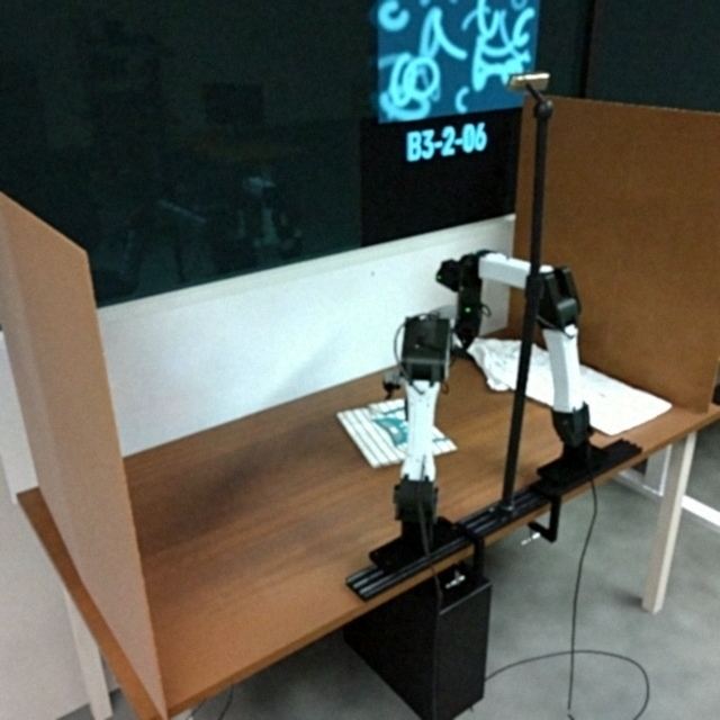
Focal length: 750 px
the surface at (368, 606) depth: 1.46 metres
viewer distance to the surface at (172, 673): 1.30 metres
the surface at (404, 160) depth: 2.22 metres
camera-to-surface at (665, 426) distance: 2.03 metres
